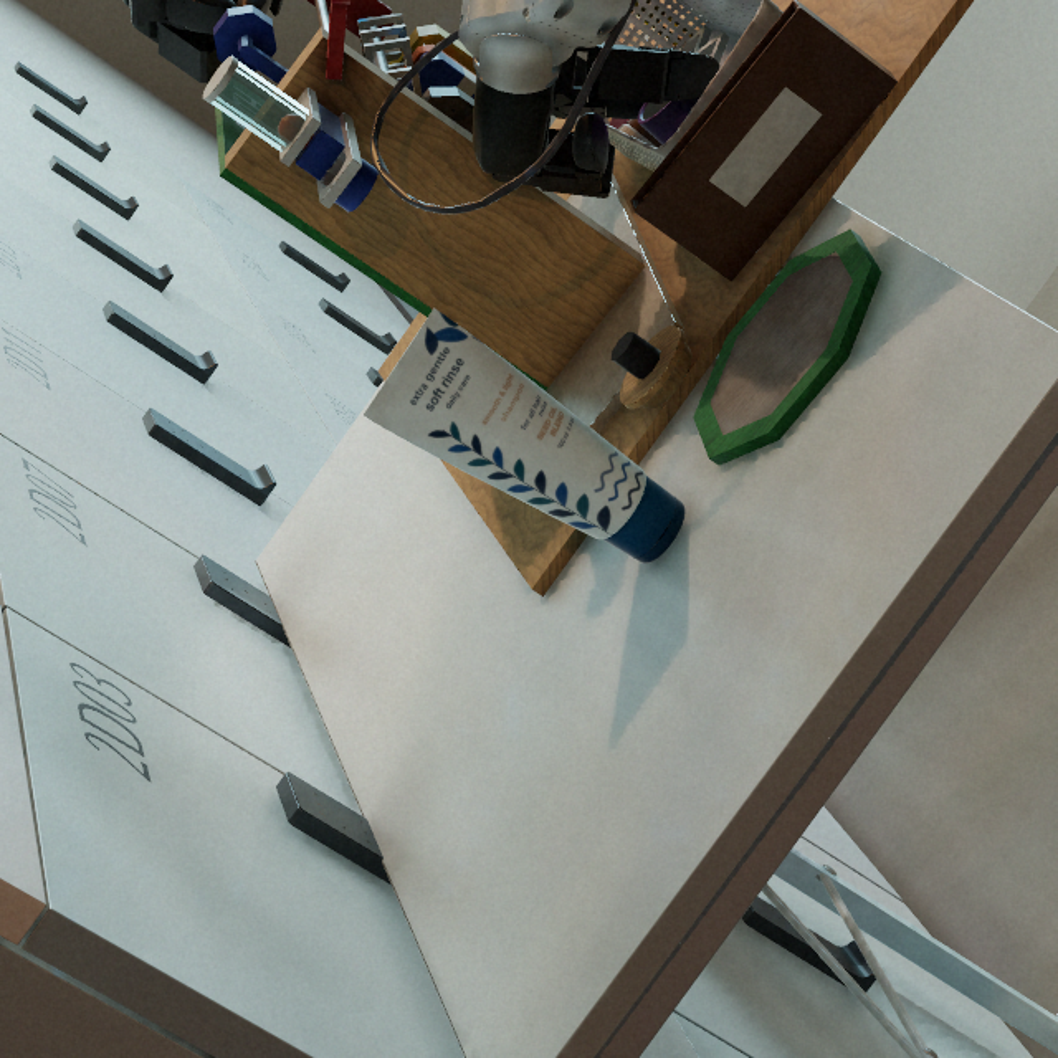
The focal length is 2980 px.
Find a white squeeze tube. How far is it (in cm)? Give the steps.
Position in the image: (462, 394)
Edges: (398, 361), (671, 543)
Span in the image = √((671 − 398)² + (543 − 361)²) = 328 px
True span ≈ 15.6 cm
Distance from the camera = focal length × true span ÷ span in the image = 2980 × 15.6 ÷ 328 = 141.7 cm
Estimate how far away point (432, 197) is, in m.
1.575
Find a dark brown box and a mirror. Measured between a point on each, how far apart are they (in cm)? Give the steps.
Dark brown box: pixel (746, 133), depth ≈ 147.2 cm
Mirror: pixel (752, 404), depth ≈ 140.2 cm
Gap in the image plane ≈ 13.7 cm
Depth gap = 147.2 − 140.2 = 7.0 cm
Straight-line distance = √(gap in the image plane² + depth gap²) = √(13.7² + 7.0²) = 15.4 cm
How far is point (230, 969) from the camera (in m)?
1.220
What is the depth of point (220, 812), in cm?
141.7
